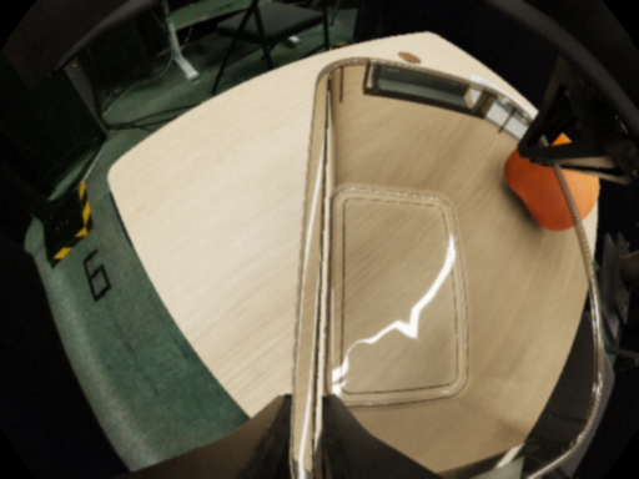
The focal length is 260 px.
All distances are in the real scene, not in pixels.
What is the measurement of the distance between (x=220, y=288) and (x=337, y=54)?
0.419m

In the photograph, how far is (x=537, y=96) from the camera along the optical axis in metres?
0.867

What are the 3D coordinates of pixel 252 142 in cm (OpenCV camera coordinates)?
(-7.6, -11.0, 27.0)

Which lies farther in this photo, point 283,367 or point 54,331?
point 54,331

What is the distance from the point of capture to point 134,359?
0.644m

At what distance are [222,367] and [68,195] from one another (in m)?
1.370

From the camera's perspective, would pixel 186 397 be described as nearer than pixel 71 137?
Yes

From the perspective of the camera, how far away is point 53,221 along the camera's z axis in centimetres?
74.1

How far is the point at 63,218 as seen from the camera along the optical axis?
79.0 centimetres

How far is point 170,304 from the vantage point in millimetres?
196

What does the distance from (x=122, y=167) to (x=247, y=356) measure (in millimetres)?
271

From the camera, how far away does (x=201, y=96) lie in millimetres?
1122

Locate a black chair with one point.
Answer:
[272,14]

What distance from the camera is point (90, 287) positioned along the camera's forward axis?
2.327 feet

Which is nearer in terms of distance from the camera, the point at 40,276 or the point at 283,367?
the point at 283,367

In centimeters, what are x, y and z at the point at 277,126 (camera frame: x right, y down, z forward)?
(-5.0, -13.5, 28.2)

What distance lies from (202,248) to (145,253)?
6.4 cm

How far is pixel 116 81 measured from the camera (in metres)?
1.051
